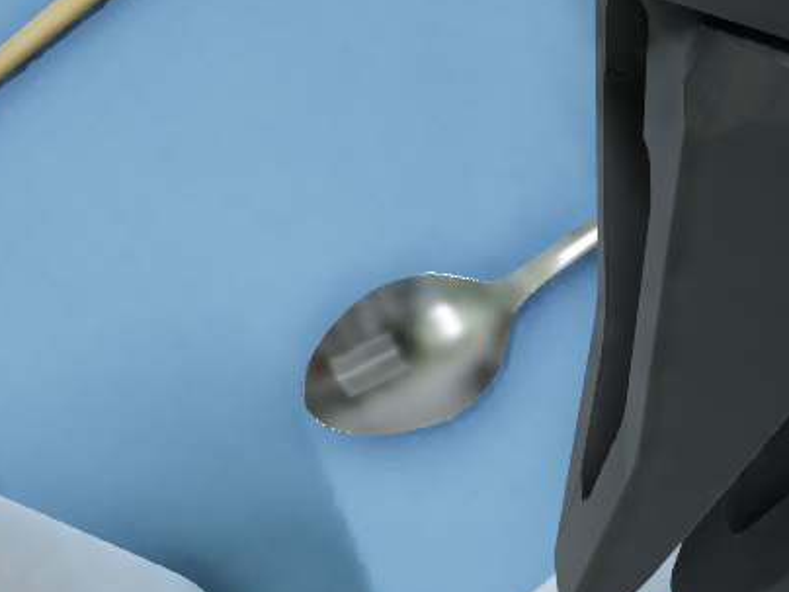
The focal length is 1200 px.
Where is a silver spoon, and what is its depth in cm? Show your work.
Position in the image: (415, 366)
Edges: (439, 273), (480, 396)
Size in pixels = √((480 - 439)² + (396 - 273)²) = 130 px
Real size ≈ 2.4 cm
Depth = focal length · real size / size in pixels = 1200 · 2.4 / 130 = 22.2 cm
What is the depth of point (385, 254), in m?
0.23
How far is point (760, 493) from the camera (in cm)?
14.1
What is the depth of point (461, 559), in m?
0.21
